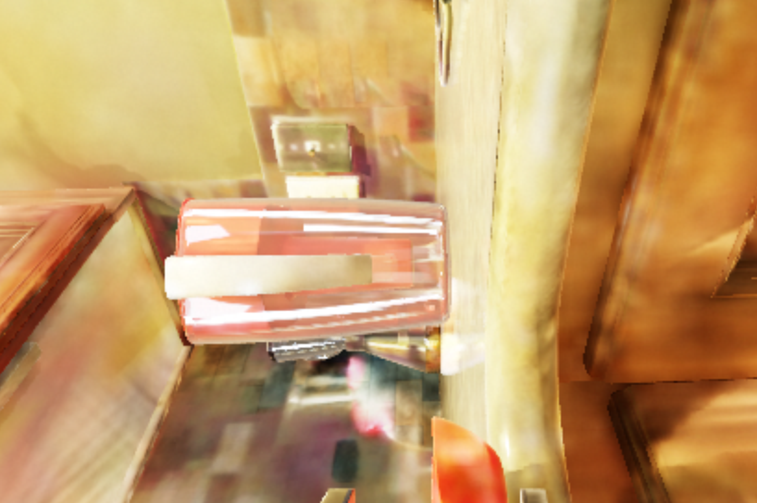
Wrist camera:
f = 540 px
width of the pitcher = 0.13 m.
